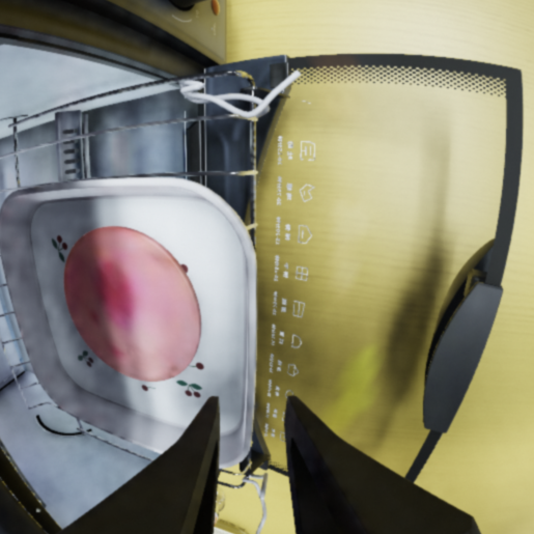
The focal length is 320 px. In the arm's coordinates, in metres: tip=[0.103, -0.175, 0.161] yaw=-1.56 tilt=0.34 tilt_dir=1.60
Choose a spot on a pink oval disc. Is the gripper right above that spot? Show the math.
Pink oval disc: at (124, 314)
Where the gripper would land: (289, 323)
Offset right in the picture ≈ -0.073 m
Offset up in the picture ≈ 0.011 m
Picture right, in the arm's axes = (cos(yaw), sin(yaw)) = (cos(-1.56), sin(-1.56)) = (0.011, -1.000)
Picture up, in the arm's axes = (-sin(yaw), cos(yaw)) = (1.000, 0.011)
Move = offset right · picture right + offset up · picture up = -0.073 · (0.011, -1.000) + 0.011 · (1.000, 0.011) = (0.010, 0.073) m
New position = tip + move = (0.103, -0.175) + (0.010, 0.073) = (0.113, -0.102) m
Length of the move = √(0.010² + 0.073²) = 0.074 m
Lined up (within 0.02 m)? 0.074 ≥ 0.02, so no
